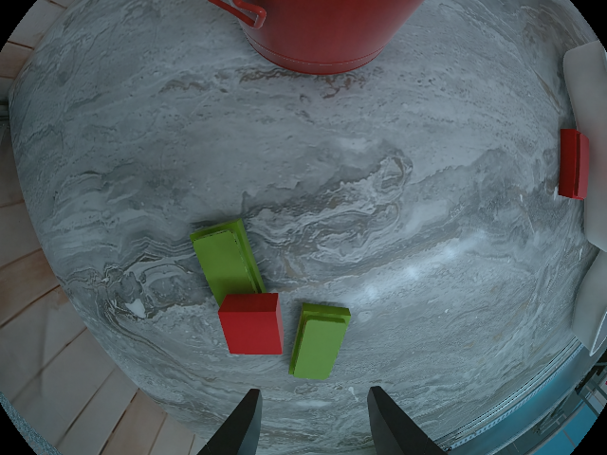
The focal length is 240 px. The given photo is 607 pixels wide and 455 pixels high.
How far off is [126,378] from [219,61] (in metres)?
0.40

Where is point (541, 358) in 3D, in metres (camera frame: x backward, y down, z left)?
(-0.204, 0.205, -0.371)

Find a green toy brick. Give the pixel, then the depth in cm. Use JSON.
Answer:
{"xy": [223, 245], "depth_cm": 12.8}

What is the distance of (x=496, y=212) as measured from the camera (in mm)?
140

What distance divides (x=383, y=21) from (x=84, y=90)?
20.6cm

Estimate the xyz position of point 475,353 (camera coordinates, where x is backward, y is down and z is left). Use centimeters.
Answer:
(-17.9, 12.8, -17.6)

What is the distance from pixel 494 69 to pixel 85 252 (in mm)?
354

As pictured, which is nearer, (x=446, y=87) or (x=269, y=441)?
(x=446, y=87)

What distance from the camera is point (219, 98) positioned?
0.12 m

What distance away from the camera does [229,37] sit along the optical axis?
0.11 meters

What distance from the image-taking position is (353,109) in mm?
123

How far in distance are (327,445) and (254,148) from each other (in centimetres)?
34.1

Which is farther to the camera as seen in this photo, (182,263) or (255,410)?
(182,263)

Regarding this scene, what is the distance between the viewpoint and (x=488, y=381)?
19.9 centimetres

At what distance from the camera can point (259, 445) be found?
0.22 meters

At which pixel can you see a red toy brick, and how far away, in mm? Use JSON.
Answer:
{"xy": [256, 322], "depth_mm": 119}

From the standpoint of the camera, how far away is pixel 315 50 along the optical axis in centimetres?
8.6

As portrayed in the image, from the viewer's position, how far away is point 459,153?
129 mm

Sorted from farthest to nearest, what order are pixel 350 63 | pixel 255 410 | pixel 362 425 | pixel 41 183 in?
pixel 362 425, pixel 41 183, pixel 350 63, pixel 255 410
